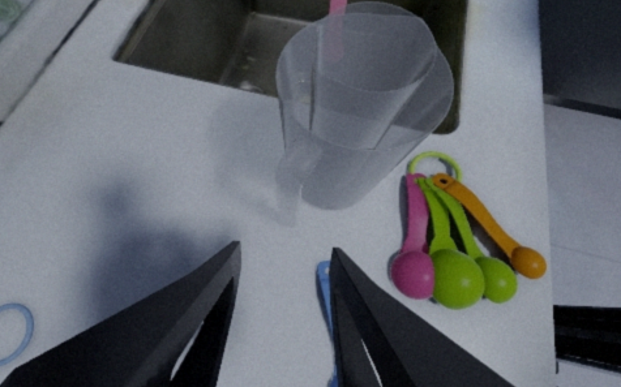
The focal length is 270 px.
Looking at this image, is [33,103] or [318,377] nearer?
[318,377]

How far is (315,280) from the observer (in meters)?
0.22

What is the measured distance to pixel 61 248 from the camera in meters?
0.21

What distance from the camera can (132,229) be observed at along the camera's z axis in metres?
0.22

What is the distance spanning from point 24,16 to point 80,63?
6.4 centimetres

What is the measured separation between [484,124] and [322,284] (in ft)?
0.76

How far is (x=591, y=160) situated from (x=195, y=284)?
1.66 metres

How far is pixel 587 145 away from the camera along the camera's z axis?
1276 millimetres

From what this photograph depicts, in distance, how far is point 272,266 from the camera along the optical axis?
0.735 feet

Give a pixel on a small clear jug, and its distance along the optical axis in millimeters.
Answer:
(346,67), 176 millimeters

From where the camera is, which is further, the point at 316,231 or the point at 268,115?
the point at 268,115

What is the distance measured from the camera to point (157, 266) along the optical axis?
214 mm

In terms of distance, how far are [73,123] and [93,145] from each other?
0.04m

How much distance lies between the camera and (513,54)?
334 mm

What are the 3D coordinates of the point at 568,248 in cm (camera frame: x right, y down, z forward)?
(91.6, 20.1, 110.1)

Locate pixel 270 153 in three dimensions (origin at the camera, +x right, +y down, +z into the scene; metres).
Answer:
(-0.043, -0.040, 0.262)

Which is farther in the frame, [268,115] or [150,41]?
[150,41]

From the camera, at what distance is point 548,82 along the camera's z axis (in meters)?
1.18
